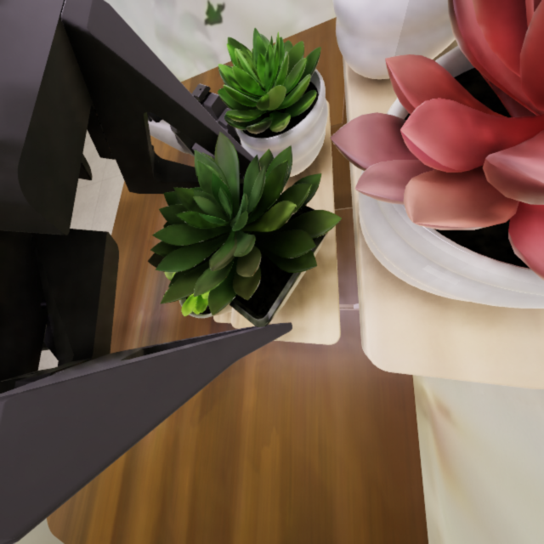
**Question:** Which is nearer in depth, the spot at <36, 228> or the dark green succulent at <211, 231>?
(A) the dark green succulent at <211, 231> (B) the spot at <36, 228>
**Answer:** (B)

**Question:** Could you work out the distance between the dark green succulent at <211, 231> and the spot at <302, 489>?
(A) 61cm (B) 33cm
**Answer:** (B)

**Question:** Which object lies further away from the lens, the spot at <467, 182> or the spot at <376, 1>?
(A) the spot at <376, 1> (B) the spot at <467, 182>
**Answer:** (A)

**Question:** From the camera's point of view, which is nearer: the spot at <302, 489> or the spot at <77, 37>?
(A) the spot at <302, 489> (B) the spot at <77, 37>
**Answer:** (B)

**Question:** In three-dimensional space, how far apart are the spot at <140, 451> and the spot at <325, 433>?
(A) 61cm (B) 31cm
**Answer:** (B)

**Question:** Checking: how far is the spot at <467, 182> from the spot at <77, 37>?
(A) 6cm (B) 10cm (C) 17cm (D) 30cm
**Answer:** (B)

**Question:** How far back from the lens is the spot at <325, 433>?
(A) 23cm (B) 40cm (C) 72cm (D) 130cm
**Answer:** (A)

